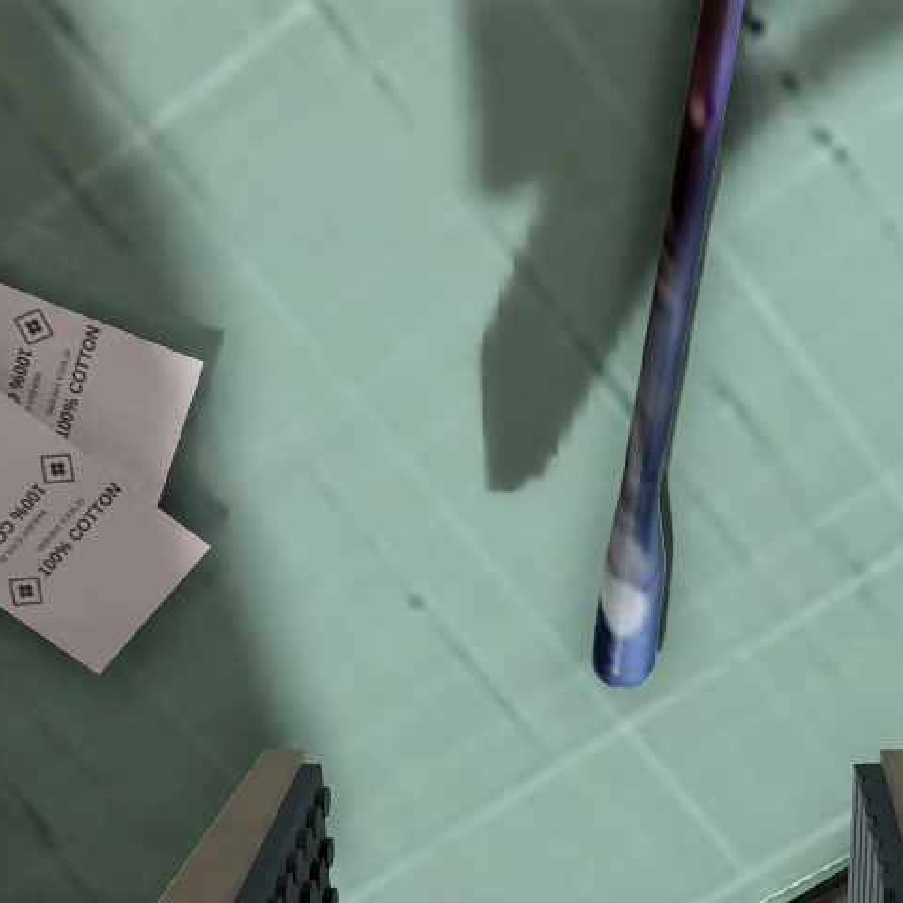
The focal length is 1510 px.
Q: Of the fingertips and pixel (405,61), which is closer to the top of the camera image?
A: Pixel (405,61) is nearer the top of the camera image than the fingertips.
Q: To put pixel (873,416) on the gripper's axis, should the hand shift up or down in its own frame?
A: In the tool frame, the vertical direction toward pixel (873,416) is up.
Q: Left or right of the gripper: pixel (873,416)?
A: Right, no doubt.
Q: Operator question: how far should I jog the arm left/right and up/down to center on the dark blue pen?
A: Go 0.4 centimeters to the right and 2.0 centimeters up.
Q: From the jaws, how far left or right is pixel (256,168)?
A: Probably 4.3 centimeters to the left.
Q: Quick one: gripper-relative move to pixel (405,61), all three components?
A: 2.3 centimeters to the left, 7.9 centimeters up and 4.0 centimeters forward, relative to the hand.
